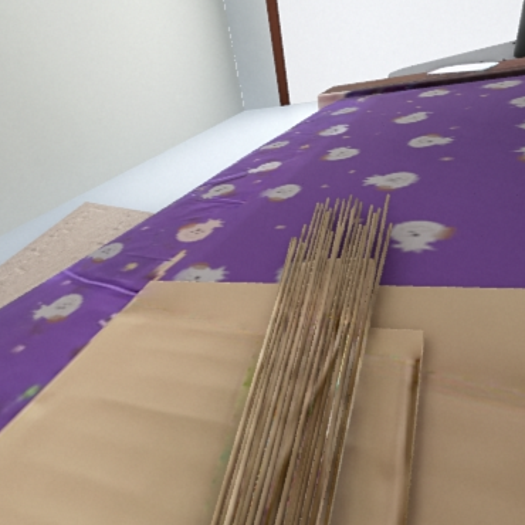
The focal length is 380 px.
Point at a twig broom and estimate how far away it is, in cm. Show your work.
Location: (295, 409)
Endpoints: (233, 449), (337, 478)
Size in pixels = sqrt((337 - 233)^2 + (478 - 449)^2) = 108 px
Physical size ≈ 4.3 cm
Distance = focal length * physical size / size in pixels = 380 * 4.3 / 108 = 15.1 cm
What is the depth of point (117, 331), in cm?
26.7
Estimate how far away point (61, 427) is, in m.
0.206
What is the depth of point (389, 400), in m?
0.167
